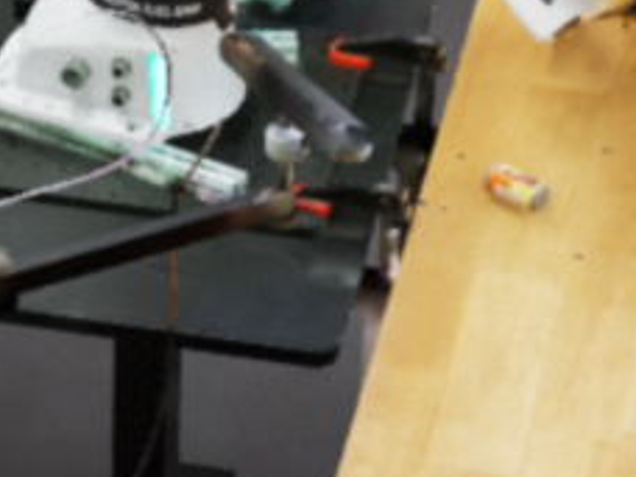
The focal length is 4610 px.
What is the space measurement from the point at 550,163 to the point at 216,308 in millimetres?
367

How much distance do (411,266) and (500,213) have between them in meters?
0.112

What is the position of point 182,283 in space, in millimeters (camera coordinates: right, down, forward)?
(-116, 38, 3961)

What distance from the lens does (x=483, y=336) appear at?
12.847ft

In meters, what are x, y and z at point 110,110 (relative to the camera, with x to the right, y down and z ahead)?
(-0.183, -0.113, 4.056)

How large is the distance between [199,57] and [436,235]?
10.19 inches

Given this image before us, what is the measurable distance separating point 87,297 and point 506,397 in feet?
1.226

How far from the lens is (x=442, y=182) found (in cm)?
408.5

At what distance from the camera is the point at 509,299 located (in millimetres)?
3956

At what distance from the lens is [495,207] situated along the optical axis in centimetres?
405.9

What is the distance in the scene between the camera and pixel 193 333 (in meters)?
3.907

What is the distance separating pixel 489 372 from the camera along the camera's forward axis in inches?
152.65

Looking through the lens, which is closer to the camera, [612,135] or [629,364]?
[629,364]

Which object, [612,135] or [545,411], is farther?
[612,135]

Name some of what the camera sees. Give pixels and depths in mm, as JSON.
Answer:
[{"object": "small yellow orange can", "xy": [495, 177], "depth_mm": 4055}]

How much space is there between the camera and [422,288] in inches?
156.07

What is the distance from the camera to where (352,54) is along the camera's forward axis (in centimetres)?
420.0
